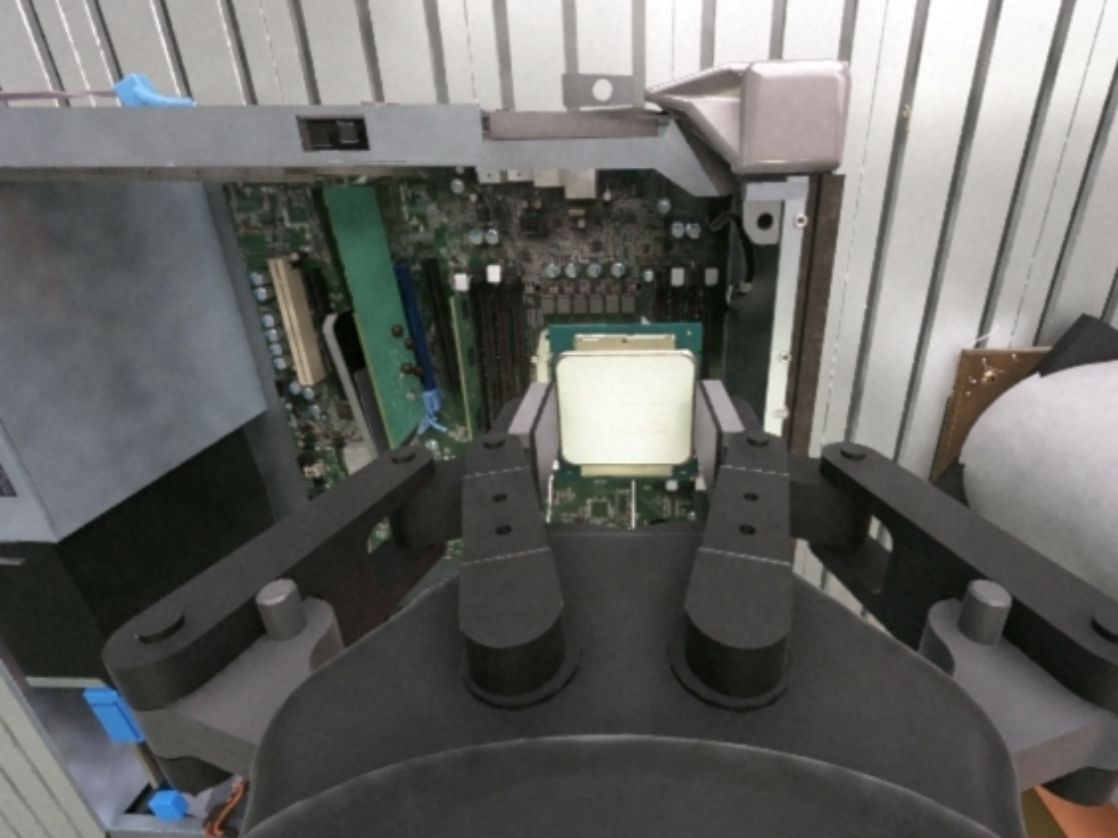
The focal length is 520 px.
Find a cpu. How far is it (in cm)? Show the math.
Location: (639, 383)
Edge pixels: (557, 402), (695, 402)
Apparent size = 695 − 557 = 138 px
Real size ≈ 4.2 cm
Depth = focal length × real size ÷ apparent size = 520 × 4.2 ÷ 138 = 15.8 cm
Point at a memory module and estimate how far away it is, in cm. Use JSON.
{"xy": [466, 329], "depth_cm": 33.3}
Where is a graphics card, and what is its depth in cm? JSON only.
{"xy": [385, 385], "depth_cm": 30.3}
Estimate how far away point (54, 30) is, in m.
0.309
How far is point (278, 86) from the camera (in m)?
0.317
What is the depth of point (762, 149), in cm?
16.5
